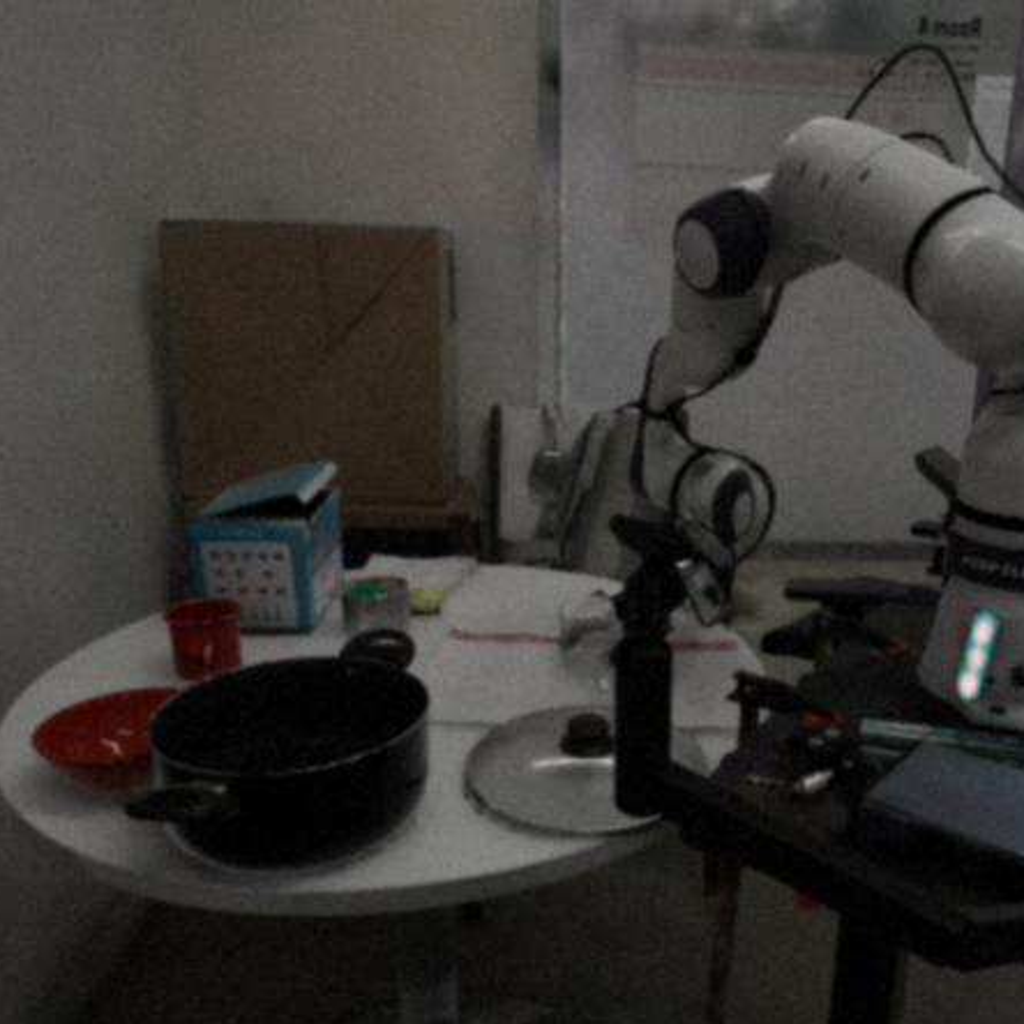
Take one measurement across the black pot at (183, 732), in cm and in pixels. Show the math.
Actual span ≈ 25.2 cm
Opposite edges: (122, 812), (431, 723)
Apparent span = √((431 − 122)² + (812 − 723)²) = 322 px
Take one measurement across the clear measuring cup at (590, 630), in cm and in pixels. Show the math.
Actual span ≈ 11.4 cm
Opposite edges: (590, 595), (590, 686)
Apparent span = 686 − 595 = 91 px
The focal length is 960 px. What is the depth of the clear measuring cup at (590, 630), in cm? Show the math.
Depth = focal length × actual span / apparent span = 960 × 11.4 / 91 = 120.3 cm
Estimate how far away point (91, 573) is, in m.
1.688
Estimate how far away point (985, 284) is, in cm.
67.5
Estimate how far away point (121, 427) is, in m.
1.794
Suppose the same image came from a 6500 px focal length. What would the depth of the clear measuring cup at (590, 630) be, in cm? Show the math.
Depth = focal length × actual span / apparent span = 6500 × 11.4 / 91 = 814.3 cm
